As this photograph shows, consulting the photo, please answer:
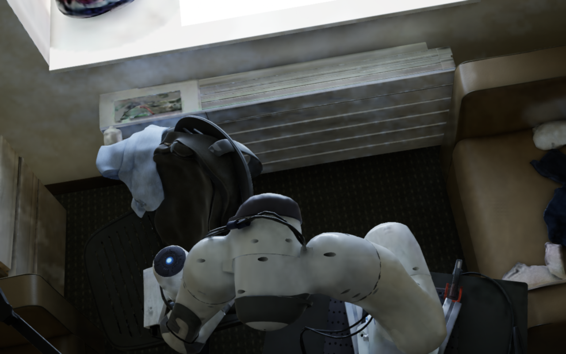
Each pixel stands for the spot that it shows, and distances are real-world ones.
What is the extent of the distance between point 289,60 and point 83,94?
0.642 m

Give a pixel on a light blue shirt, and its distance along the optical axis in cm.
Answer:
(129, 166), 211.3 cm

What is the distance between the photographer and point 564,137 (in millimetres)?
2284

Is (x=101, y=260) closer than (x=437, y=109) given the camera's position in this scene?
Yes

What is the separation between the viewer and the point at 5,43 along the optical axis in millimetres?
2114

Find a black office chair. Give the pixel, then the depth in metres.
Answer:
(111, 332), 2.165 metres

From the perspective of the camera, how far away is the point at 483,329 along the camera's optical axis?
1.791 meters

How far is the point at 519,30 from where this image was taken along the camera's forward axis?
7.763ft

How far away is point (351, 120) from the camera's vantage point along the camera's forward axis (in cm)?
245.4

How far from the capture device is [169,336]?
1520mm

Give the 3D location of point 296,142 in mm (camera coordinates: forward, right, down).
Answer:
(2529, 44, -114)

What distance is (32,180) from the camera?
8.231 feet

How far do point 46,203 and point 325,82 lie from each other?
1042 mm

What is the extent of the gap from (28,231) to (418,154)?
1383 mm

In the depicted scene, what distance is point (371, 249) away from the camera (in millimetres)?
1254

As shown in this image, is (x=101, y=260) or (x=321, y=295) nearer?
(x=321, y=295)

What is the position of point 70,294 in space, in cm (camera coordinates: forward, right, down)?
(272.4, -75.2, 41.5)

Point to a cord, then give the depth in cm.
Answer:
(507,297), 181.3 cm

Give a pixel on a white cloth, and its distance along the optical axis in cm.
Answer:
[550, 140], 228.4 cm

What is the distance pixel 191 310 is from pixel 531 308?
912 mm

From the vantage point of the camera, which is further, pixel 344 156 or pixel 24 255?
pixel 344 156
